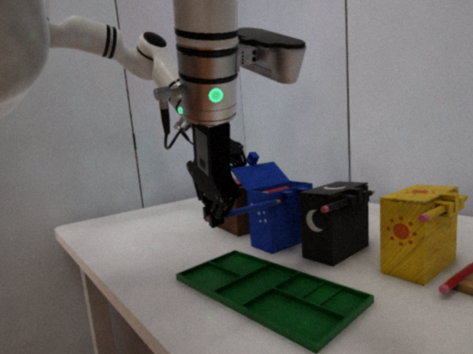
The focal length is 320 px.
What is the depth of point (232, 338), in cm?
31.3
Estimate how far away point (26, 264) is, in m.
0.76
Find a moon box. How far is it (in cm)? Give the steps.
Position in the image: (335, 239)
Opposite edges: (333, 182), (337, 264)
Span in the image = √((337 − 333)² + (264 − 182)²) = 82 px
Real span ≈ 12.6 cm
Depth = focal length × real span / span in the image = 320 × 12.6 / 82 = 49.2 cm
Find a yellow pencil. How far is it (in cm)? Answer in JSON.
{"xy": [423, 219], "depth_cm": 34.6}
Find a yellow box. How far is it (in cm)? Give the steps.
Position in the image: (400, 249)
Opposite edges: (422, 184), (422, 285)
Span in the image = 285 − 184 = 101 px
Real span ≈ 13.3 cm
Depth = focal length × real span / span in the image = 320 × 13.3 / 101 = 42.1 cm
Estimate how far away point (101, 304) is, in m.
0.79
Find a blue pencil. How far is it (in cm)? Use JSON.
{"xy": [233, 211], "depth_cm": 43.9}
